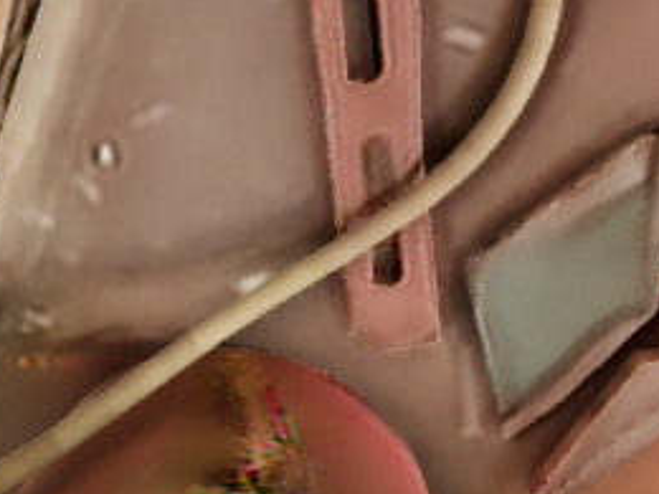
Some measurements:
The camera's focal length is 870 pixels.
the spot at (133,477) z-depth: 0.182 m
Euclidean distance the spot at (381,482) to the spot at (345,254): 0.057 m
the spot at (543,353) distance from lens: 0.237 m
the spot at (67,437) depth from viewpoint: 0.191 m
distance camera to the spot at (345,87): 0.211 m
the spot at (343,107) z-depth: 0.213 m
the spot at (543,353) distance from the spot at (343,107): 0.086 m
